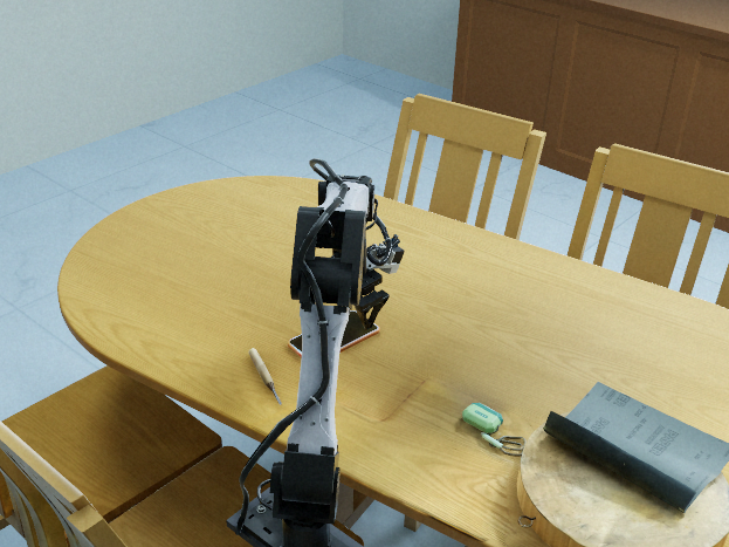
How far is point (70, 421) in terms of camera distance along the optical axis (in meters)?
1.939

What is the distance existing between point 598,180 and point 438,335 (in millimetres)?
643

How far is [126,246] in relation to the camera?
1914mm

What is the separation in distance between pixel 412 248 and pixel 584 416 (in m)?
0.632

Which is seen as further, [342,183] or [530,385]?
[530,385]

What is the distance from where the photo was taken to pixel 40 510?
151.2 centimetres

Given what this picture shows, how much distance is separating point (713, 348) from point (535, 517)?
0.595 metres

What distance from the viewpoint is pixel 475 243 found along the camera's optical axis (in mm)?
1963

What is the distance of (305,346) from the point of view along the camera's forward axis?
1.186 metres

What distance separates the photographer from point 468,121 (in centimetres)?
219.5

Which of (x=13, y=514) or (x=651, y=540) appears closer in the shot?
(x=651, y=540)

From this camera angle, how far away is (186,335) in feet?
5.441

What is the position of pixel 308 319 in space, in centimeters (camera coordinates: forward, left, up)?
(118.7, 7.4, -6.0)

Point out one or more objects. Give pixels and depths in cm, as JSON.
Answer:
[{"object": "chair", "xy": [623, 164], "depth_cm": 202.5}, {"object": "grey sandpaper sheet", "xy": [685, 456], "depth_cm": 135.5}]

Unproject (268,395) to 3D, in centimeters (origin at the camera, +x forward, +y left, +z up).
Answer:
(152.5, 16.2, -20.6)

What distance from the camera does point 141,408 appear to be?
197.9 cm

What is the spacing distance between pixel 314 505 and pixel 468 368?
497 mm

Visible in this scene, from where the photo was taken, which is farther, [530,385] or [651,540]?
[530,385]
